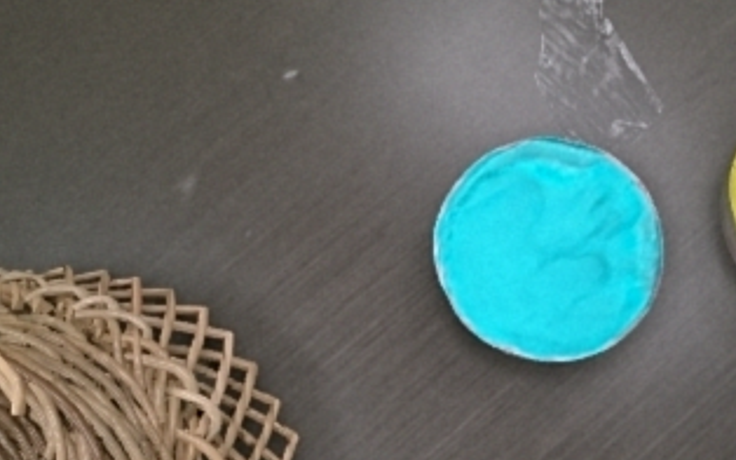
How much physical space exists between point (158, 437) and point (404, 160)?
5.51 inches

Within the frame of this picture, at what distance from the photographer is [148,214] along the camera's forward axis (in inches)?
11.07

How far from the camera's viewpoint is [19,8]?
320 millimetres

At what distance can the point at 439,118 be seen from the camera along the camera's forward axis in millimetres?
260

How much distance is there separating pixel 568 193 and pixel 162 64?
0.196 meters

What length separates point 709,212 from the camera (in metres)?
0.224

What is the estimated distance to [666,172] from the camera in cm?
23.1

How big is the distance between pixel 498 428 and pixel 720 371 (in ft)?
0.298

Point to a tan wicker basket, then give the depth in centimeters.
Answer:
[15, 397], 18.9 centimeters

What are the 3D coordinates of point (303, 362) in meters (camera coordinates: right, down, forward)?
(-0.024, 0.055, 0.251)

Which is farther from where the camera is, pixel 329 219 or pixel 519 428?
pixel 329 219

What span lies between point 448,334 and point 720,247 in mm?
117

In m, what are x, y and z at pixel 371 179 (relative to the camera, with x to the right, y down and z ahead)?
(0.004, -0.022, 0.261)

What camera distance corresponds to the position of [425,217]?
252mm

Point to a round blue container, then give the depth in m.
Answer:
[542,214], 0.221 m

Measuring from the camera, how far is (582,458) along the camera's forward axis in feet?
0.711

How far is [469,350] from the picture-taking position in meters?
0.236

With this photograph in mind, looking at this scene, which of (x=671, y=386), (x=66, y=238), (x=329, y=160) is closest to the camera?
(x=671, y=386)

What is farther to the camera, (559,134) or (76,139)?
(76,139)
